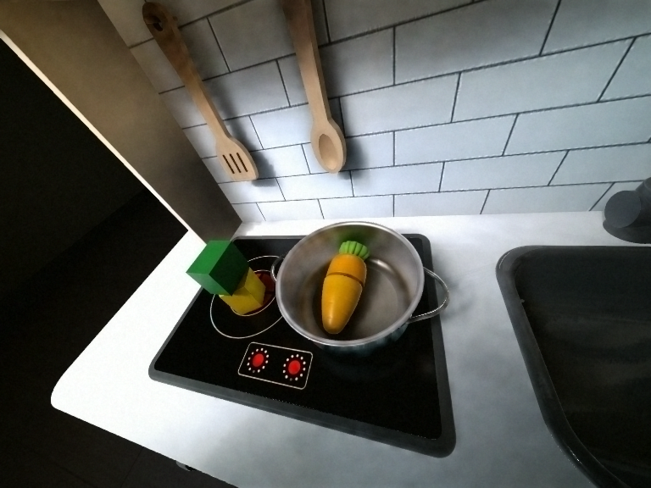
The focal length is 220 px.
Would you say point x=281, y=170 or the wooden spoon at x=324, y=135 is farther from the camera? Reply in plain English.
The more distant is point x=281, y=170.

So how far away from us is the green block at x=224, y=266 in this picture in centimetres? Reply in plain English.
Close to 19.5 centimetres.

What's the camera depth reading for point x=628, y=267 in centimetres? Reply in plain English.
I'd say 19.3 centimetres.

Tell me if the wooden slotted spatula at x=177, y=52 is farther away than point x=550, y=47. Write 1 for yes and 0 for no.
1

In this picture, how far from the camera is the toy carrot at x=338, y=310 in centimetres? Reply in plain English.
Somewhere near 18.1 centimetres.

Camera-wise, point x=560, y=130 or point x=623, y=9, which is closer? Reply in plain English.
It looks like point x=623, y=9 is nearer.

